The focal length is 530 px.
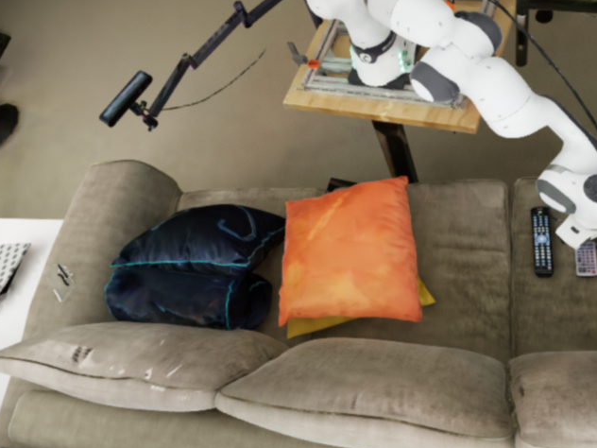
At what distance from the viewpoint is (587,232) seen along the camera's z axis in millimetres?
1258

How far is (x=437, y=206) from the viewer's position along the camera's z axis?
1.655m

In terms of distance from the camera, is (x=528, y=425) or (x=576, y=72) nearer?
(x=528, y=425)

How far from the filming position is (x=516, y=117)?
1111 mm

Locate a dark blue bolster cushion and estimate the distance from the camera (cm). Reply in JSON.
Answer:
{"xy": [222, 309], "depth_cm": 146.0}

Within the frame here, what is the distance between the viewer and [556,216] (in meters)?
1.508

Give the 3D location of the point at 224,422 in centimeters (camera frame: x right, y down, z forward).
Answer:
(-17.9, 47.8, 130.5)

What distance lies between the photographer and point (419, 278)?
5.106ft

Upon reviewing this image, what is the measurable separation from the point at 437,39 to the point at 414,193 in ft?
2.226

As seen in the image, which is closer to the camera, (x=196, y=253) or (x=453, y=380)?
(x=453, y=380)

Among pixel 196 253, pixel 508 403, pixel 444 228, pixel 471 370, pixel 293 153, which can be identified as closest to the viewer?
pixel 508 403

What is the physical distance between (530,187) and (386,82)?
53.1cm

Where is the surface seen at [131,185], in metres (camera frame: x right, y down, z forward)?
(-0.570, -0.131, 1.824)

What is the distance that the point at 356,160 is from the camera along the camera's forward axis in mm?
2410

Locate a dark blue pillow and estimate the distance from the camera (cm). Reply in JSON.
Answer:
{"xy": [180, 246], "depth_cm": 150.9}

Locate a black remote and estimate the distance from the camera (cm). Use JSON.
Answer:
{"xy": [543, 227], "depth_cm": 148.6}

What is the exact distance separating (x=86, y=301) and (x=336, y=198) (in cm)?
83.0

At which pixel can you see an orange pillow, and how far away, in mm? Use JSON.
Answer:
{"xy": [354, 276], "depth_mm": 1422}

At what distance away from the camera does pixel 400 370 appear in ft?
3.773

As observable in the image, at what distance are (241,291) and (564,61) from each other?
5.726 ft

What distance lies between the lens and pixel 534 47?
2.348 metres
